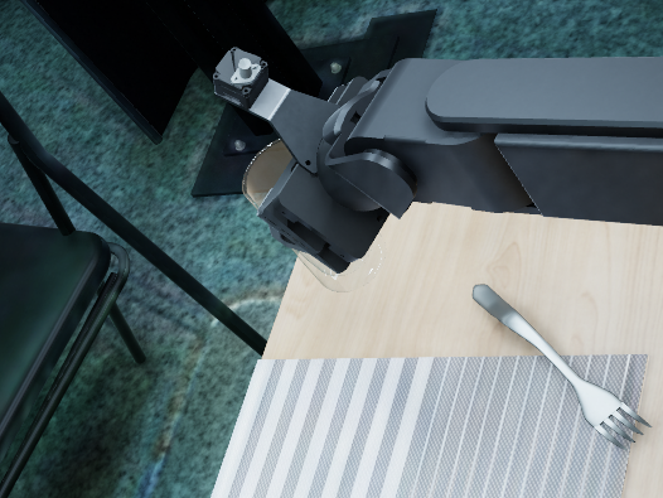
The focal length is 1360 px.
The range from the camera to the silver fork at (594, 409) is 0.84m.
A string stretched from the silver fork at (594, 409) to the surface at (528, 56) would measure 1.40m.
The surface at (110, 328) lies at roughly 2.28m from the camera.
